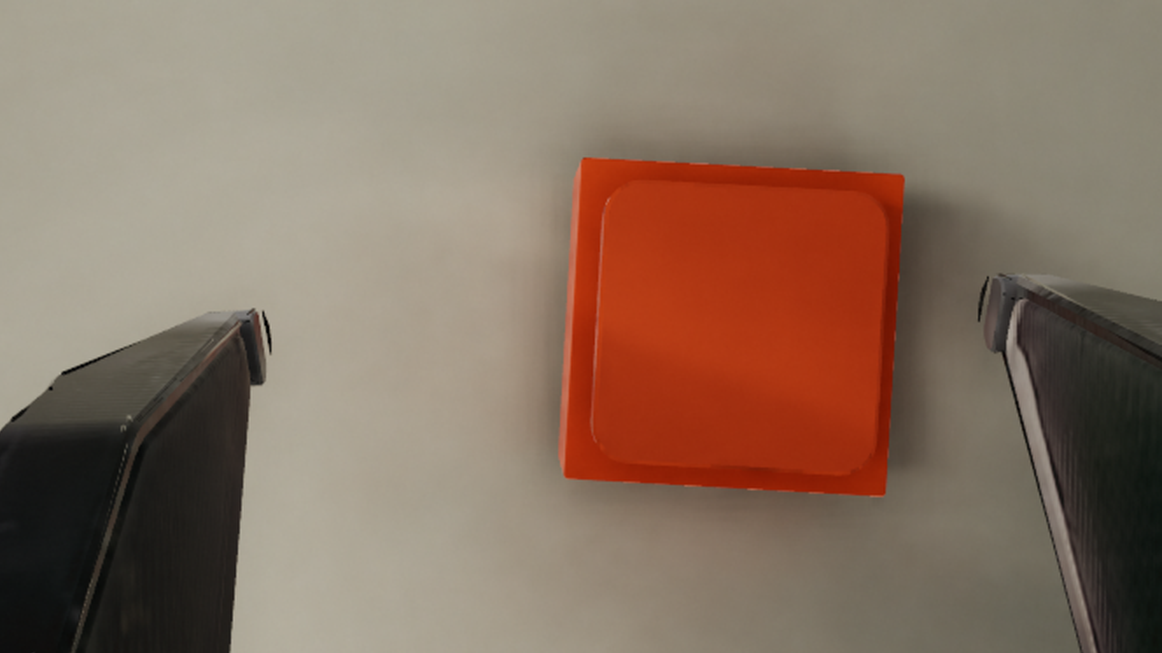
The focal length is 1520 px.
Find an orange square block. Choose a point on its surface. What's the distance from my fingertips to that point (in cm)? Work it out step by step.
Where the fingertips would meet: pixel (624, 321), depth ≈ 10.8 cm
Orange square block: pixel (795, 344), depth ≈ 14.1 cm
Ahead = object depth - fingertip depth = 14.1 - 10.8 = 3.3 cm
Right of the fingertips ≈ 1.9 cm
Down from the fingertips ≈ 0.2 cm
Total distance = sqrt(ahead^2 + right^2 + down^2) = sqrt(3.3^2 + 1.9^2 + 0.2^2) = 3.8 cm
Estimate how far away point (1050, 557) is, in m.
0.17
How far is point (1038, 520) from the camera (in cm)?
16.6
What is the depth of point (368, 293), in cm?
16.7
